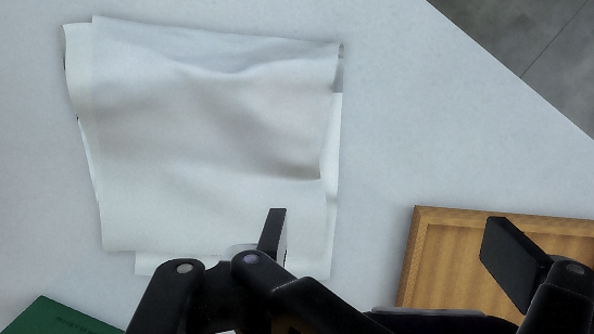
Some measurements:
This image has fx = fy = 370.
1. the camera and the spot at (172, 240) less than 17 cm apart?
No.
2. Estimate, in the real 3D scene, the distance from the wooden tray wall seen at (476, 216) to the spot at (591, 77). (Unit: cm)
112.6 cm.
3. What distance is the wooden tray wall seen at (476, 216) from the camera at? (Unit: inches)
14.3 in.
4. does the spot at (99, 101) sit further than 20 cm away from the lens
Yes.
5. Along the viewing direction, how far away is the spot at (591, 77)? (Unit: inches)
44.6 in.
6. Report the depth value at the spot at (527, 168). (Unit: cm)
36.0 cm.
